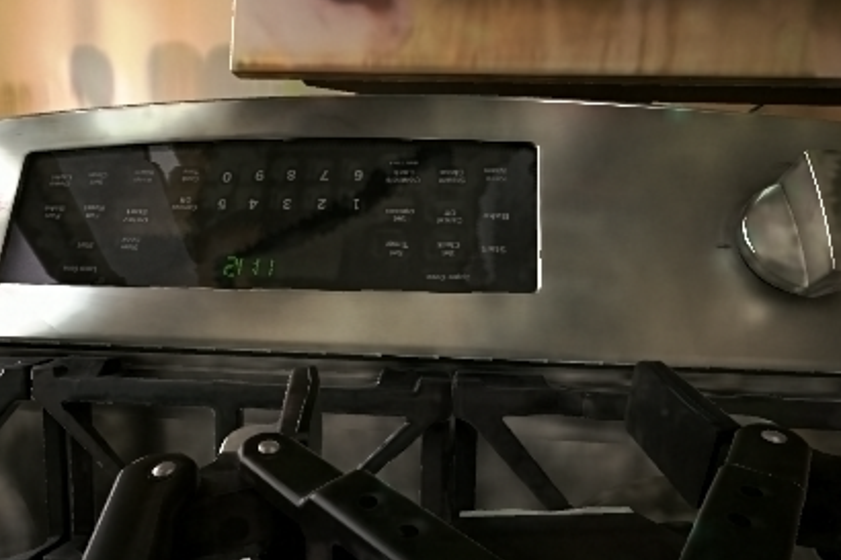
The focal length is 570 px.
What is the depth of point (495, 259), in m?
0.285
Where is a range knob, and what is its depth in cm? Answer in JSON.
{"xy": [809, 257], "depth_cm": 24.1}
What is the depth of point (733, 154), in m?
0.278
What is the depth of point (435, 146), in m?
0.306
